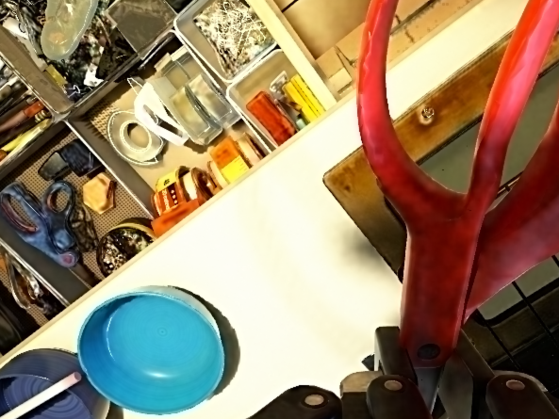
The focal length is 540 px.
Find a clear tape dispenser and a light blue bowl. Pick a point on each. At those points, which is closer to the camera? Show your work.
Clear tape dispenser: at (187, 114), depth ~ 54.0 cm
Light blue bowl: at (143, 364), depth ~ 48.5 cm
Comparison: 48.5 < 54.0
Closer to the camera: light blue bowl
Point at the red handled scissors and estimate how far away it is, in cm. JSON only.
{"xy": [554, 214], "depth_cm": 11.9}
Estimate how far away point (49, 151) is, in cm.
61.4
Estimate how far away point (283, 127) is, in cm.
55.3
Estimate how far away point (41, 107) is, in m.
0.56
